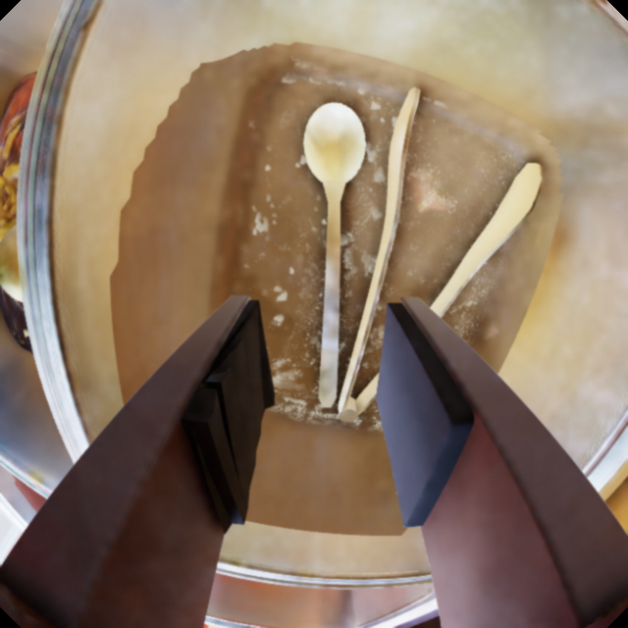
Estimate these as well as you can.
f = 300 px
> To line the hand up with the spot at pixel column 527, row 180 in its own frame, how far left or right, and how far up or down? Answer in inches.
right by 5.7, then up by 2.4
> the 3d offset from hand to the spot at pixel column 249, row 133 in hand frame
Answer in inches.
left by 1.9, then up by 3.1, then forward by 5.8
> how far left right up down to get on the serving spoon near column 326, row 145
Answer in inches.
right by 0.1, then up by 2.7
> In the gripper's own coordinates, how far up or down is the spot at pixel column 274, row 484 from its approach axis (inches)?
down by 6.0
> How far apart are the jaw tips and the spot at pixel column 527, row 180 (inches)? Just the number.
7.8
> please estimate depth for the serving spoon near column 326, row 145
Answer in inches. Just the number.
6.8
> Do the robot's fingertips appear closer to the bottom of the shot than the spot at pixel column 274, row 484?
no
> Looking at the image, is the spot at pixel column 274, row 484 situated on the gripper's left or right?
left
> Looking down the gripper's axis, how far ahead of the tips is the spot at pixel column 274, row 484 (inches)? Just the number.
2.7
